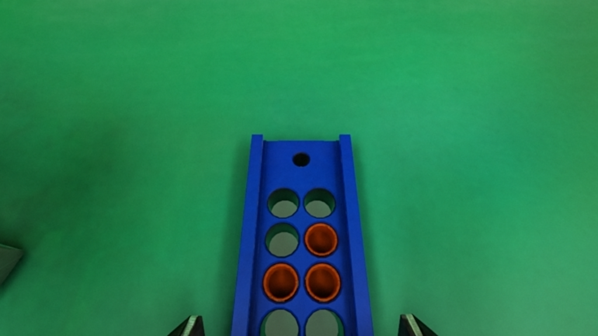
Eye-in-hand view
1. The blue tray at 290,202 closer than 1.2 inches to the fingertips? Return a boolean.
False
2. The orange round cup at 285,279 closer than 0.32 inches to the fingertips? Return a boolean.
False
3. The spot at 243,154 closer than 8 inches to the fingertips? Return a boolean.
True
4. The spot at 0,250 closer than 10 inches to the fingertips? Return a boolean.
True
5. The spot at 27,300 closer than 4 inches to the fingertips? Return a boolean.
False
